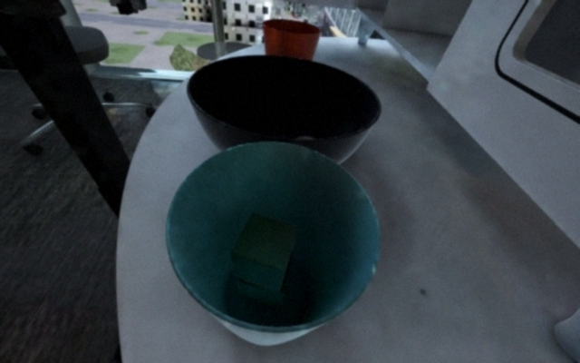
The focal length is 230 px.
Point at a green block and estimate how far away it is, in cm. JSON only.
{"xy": [255, 253], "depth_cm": 10.3}
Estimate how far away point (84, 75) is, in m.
0.398
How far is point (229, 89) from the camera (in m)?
0.253
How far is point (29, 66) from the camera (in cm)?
32.7
